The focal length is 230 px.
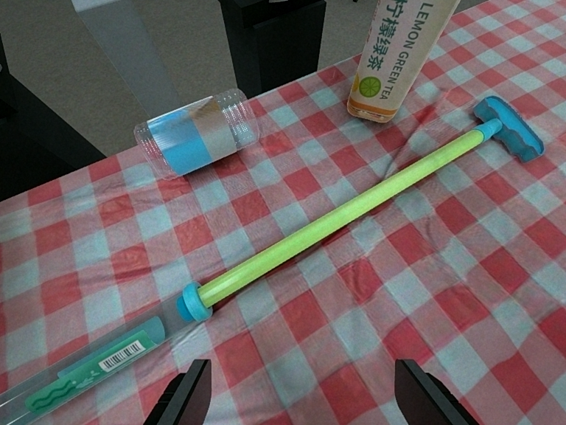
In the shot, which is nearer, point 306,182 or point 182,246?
point 182,246

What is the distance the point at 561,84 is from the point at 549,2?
20.9 cm

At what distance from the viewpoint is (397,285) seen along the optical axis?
0.686ft

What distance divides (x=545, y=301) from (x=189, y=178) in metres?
0.360

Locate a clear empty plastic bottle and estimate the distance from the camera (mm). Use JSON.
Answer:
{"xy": [179, 153], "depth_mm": 213}

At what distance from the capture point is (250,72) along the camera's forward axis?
467mm

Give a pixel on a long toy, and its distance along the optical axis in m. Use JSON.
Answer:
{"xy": [107, 362], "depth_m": 0.162}

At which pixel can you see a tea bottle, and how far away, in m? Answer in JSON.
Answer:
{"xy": [397, 62], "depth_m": 0.214}

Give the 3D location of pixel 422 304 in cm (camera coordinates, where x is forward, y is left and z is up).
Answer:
(20.3, -12.4, -8.1)

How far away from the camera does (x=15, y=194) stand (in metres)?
0.365

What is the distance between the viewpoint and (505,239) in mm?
226

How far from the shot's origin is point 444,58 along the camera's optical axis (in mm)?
331

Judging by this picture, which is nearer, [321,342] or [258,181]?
[321,342]

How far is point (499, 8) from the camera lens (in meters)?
0.379

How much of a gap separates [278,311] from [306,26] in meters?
0.468

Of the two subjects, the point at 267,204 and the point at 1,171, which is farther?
the point at 1,171

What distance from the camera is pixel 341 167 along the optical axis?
25.9 cm

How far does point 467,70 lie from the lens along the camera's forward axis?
1.053ft

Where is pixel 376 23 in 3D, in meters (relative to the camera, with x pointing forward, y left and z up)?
(0.196, -0.081, 0.162)

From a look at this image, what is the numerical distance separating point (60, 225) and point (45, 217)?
0.021m
